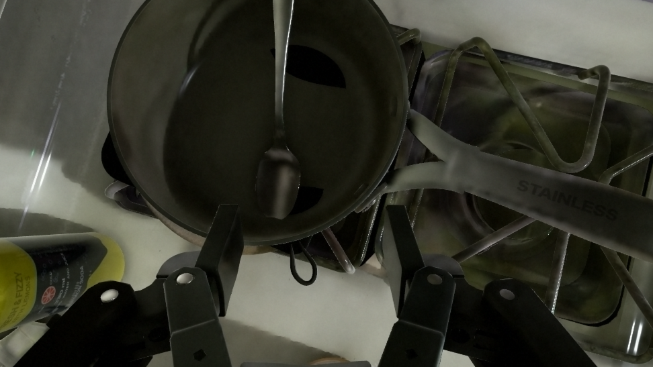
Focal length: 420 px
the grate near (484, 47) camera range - 32.8 centimetres
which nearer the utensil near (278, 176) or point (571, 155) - The utensil near (278, 176)
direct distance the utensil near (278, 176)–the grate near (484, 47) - 18.9 centimetres
